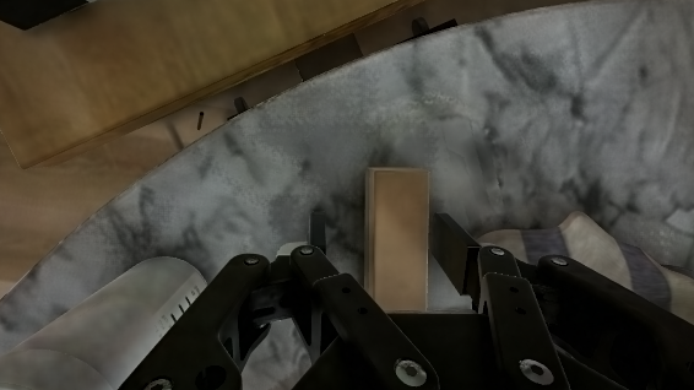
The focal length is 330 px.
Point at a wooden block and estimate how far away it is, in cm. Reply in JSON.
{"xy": [405, 263], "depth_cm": 14.6}
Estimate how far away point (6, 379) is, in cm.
8.1
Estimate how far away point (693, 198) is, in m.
0.179
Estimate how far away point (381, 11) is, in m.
0.202
